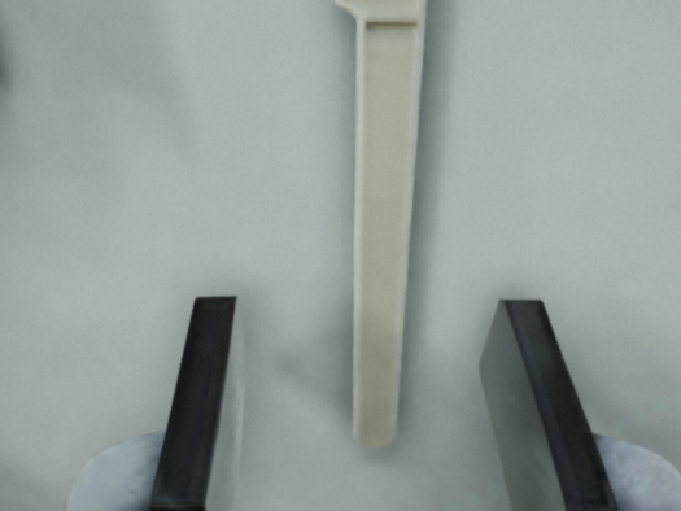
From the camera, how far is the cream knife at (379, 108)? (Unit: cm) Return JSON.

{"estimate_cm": 10.6}

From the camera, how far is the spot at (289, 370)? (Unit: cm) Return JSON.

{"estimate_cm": 12.2}

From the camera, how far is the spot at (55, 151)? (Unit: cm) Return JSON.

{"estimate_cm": 10.9}

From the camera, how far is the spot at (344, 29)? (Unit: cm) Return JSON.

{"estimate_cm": 10.7}

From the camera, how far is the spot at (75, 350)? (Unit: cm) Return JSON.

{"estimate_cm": 11.9}

